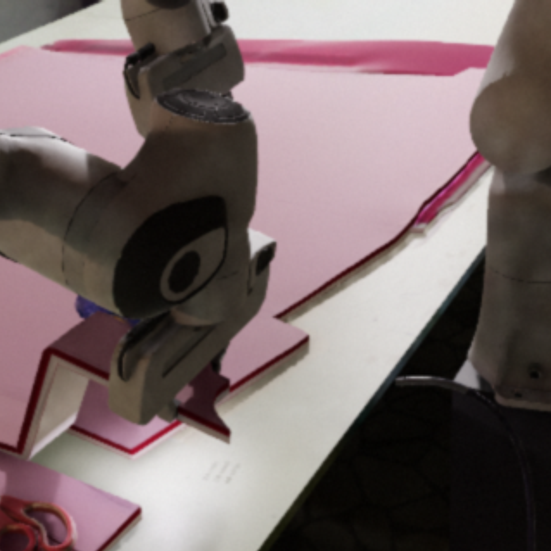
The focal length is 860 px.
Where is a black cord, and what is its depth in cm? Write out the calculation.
Pixel: (453, 384)
Edges: (395, 379), (468, 387)
Apparent size = √((468 - 395)² + (387 - 379)²) = 73 px
Actual size ≈ 6.9 cm
Depth = focal length × actual size / apparent size = 860 × 6.9 / 73 = 81.3 cm
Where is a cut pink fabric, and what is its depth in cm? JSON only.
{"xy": [25, 437], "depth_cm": 94.6}
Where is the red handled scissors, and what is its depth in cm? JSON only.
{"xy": [6, 512], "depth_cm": 88.9}
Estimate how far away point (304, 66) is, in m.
2.113
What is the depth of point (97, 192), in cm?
57.6
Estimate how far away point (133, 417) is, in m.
0.700
